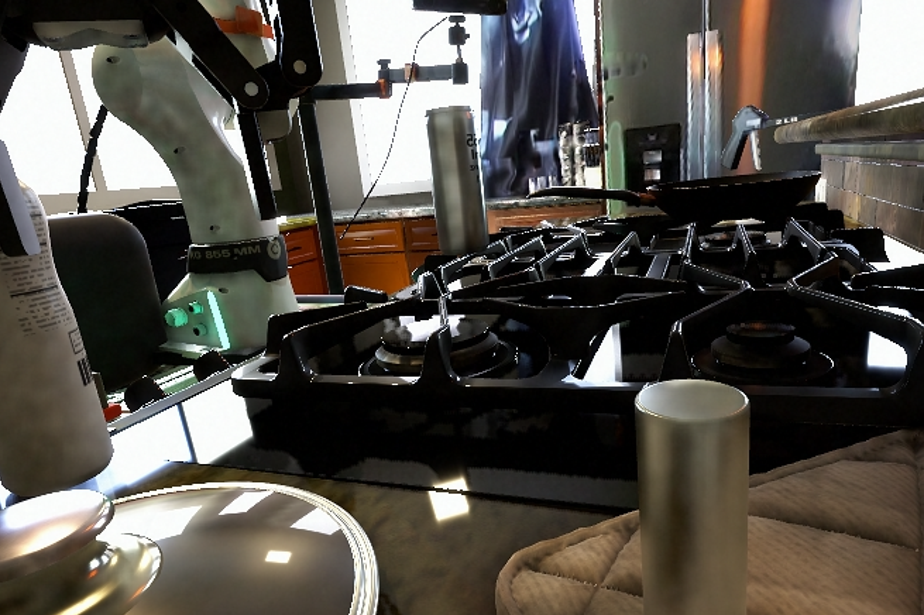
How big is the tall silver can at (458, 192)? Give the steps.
Actual size: about 15.3 cm
Opposite edges: (448, 106), (466, 254)
Size in the image = sqrt((466 - 448)^2 + (254 - 106)^2) = 149 px
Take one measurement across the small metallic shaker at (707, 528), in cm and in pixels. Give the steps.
Actual size: about 2.3 cm
Opposite edges: (640, 528), (747, 528)
Size in the image = 747 - 640 = 107 px
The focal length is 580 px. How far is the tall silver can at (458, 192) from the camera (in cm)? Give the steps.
Depth = focal length * actual size / size in the image = 580 * 15.3 / 149 = 59.6 cm
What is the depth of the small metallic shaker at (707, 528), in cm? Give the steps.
Depth = focal length * actual size / size in the image = 580 * 2.3 / 107 = 12.5 cm
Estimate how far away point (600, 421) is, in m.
0.321
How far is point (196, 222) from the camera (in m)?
0.733
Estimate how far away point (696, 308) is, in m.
0.470
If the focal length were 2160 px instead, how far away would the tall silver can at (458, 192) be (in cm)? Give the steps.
Depth = focal length * actual size / size in the image = 2160 * 15.3 / 149 = 221.8 cm
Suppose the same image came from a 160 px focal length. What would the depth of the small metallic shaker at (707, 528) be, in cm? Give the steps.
Depth = focal length * actual size / size in the image = 160 * 2.3 / 107 = 3.4 cm
